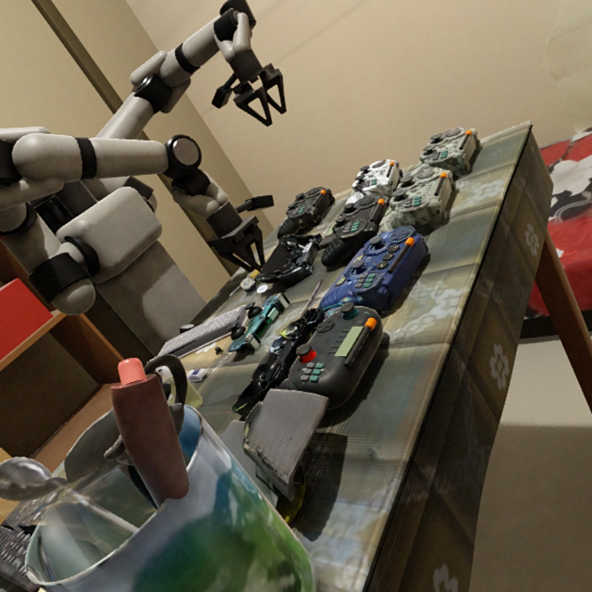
Does the gap between the lens and the grey camo controller near [421, 196] exceed 40cm? Yes or no?
Answer: yes
Does the gap between the lens and the opened black controller shell near [294, 255] exceed 43cm? Yes or no?
Answer: yes
Does the gap between the lens and the teal circuit board near [237, 345] exceed 200cm? Yes or no?
Answer: no
Does the gap between the lens and the brown tapered cylinder near [160, 440] exceed 10cm? Yes or no?
Answer: yes
Does the gap between the lens and the blue controller near [385, 275] exceed 30cm? Yes or no?
Answer: yes
